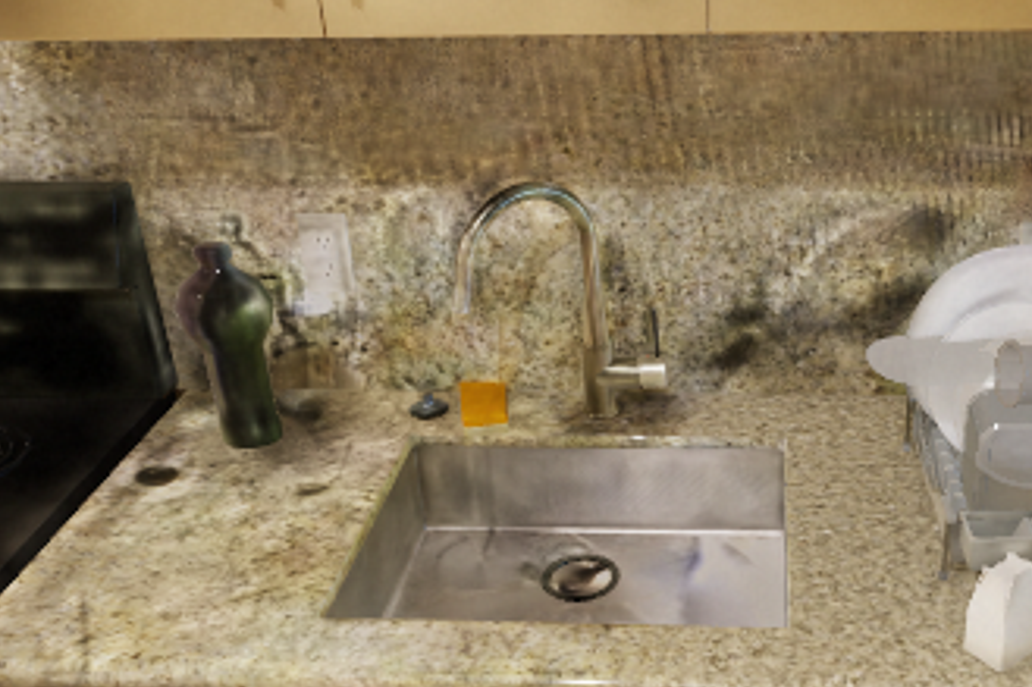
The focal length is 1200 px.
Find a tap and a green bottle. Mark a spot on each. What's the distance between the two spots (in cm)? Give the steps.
Tap: at (600, 365), depth ≈ 165.2 cm
Green bottle: at (205, 312), depth ≈ 152.3 cm
Difference in the image plane ≈ 49.5 cm
Depth difference = 165.2 - 152.3 = 12.9 cm
Total distance = sqrt(difference in the image plane^2 + depth difference^2) = sqrt(49.5^2 + 12.9^2) = 51.2 cm
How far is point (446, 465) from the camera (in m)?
1.679
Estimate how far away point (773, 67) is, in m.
1.520
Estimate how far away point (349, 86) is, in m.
1.566
